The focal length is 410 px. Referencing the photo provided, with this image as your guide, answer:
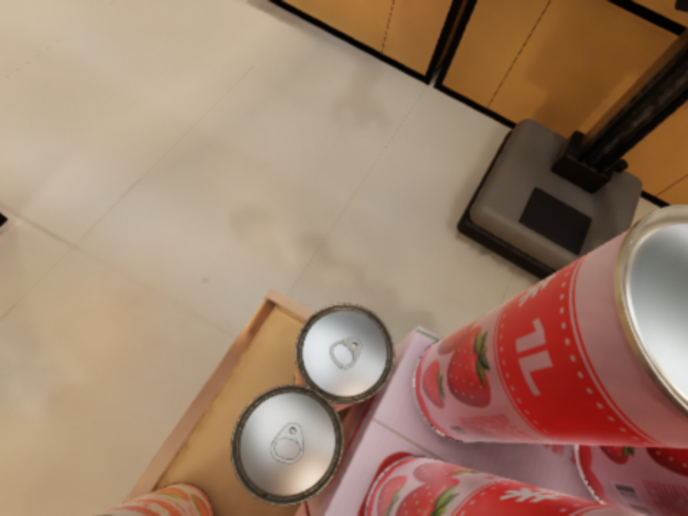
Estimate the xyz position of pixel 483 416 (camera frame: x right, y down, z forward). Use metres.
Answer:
(0.077, 0.087, 0.224)

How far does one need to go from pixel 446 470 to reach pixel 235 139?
55.18 inches

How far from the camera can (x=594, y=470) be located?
29.5 centimetres

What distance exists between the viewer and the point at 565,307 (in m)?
0.150

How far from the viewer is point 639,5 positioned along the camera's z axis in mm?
1103

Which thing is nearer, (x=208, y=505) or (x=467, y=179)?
(x=208, y=505)

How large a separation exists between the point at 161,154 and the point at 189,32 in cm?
57.5

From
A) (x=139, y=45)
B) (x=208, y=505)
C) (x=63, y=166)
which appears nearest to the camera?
(x=208, y=505)

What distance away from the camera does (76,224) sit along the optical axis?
126.7cm

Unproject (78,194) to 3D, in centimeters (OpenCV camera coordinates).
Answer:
(-80.6, -19.4, 130.6)

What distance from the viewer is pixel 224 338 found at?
1.181 meters

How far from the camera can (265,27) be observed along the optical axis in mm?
1686

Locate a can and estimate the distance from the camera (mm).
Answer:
(274, 445), 299 mm

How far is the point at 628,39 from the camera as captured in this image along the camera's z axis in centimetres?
118.5

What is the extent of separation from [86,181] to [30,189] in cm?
15.1

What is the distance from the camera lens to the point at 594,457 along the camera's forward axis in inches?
11.62

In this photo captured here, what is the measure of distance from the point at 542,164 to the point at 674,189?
1.982 ft

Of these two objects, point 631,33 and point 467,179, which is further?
point 467,179
